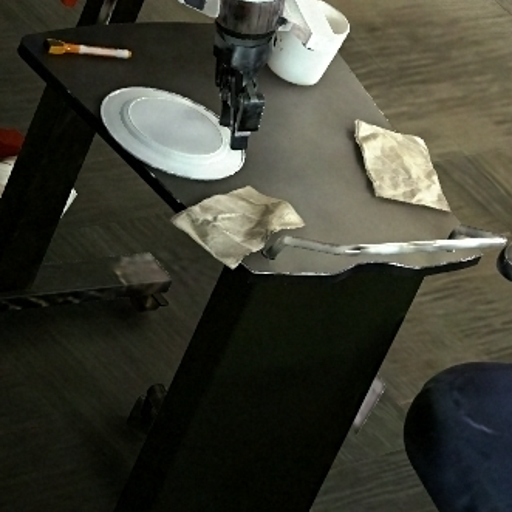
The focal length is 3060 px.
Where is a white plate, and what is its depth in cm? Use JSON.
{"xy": [194, 150], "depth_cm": 378.1}
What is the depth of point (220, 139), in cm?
382.9
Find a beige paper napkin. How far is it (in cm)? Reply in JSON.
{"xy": [226, 240], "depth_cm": 365.9}
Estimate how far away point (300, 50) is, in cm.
402.0
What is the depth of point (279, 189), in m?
3.82
